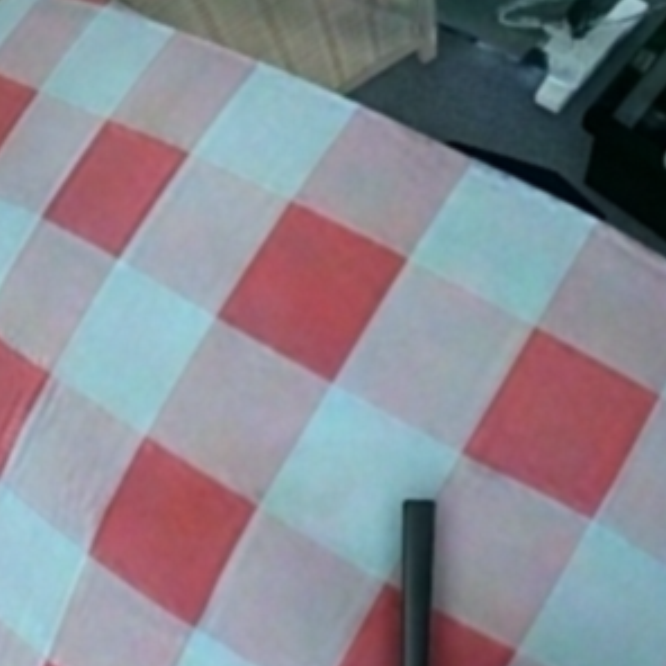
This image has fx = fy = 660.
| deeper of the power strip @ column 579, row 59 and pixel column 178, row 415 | power strip @ column 579, row 59 |
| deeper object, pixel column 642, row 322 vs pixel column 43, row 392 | pixel column 43, row 392 |
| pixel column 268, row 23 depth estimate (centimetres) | 78.9 |
